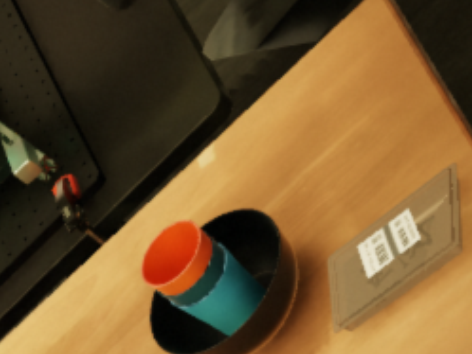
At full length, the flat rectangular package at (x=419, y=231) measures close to 16 cm.
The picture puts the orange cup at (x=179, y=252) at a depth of 396 cm.
